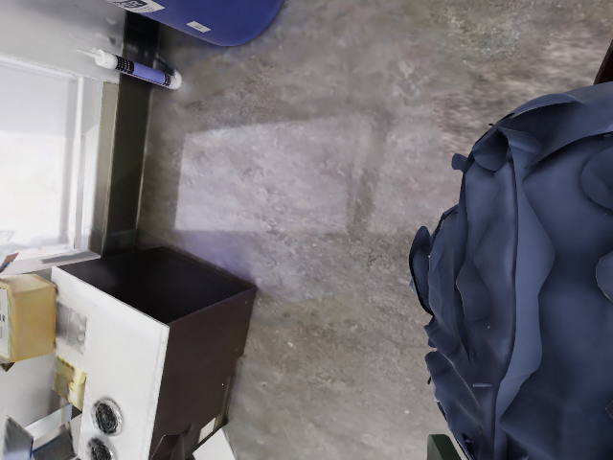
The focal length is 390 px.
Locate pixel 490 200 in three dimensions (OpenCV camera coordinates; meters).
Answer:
(0.111, -0.018, 0.235)

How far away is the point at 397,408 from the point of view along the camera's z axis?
4.185 feet

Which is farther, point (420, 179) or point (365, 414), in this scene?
point (365, 414)

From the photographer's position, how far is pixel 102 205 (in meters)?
1.57

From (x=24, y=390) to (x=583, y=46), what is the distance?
2099mm

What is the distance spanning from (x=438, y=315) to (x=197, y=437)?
1371mm

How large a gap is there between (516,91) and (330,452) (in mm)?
1312

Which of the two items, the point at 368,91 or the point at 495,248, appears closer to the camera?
the point at 495,248

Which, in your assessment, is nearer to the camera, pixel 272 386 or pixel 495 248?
pixel 495 248

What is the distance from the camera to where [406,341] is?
48.70 inches

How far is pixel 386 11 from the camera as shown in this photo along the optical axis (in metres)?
1.15

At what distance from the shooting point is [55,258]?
1.50 meters

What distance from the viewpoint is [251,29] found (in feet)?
4.19

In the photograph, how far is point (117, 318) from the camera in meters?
1.14

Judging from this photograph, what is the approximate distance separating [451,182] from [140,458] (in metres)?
1.23

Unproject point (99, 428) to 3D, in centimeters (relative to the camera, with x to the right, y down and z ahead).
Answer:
(-65.6, 62.9, 123.6)

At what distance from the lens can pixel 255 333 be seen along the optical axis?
1.49 meters
